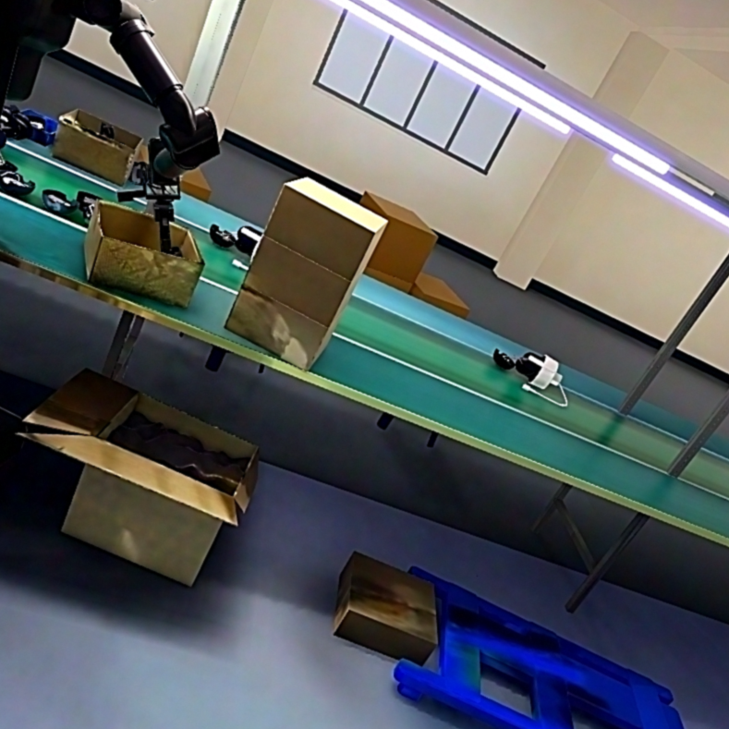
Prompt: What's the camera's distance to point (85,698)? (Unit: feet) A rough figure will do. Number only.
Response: 6

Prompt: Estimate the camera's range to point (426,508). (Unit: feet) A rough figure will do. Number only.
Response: 11

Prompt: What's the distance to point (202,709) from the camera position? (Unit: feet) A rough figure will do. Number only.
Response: 6

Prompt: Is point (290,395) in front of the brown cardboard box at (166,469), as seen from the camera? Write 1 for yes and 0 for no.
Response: 0

